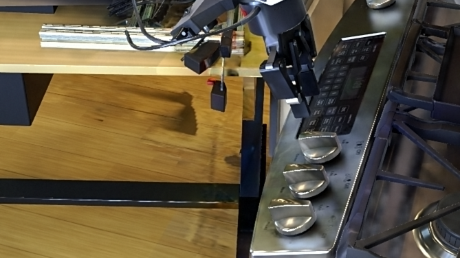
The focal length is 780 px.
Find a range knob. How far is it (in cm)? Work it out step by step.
Pixel: (315, 141)
Edges: (301, 149), (341, 146)
Apparent size = √((341 − 301)² + (149 − 146)²) = 40 px
Physical size ≈ 5.5 cm
Depth = focal length × physical size ÷ apparent size = 780 × 5.5 ÷ 40 = 107.2 cm
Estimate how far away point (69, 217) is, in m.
2.248
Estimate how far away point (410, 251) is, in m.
0.980
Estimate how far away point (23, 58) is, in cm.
159.3
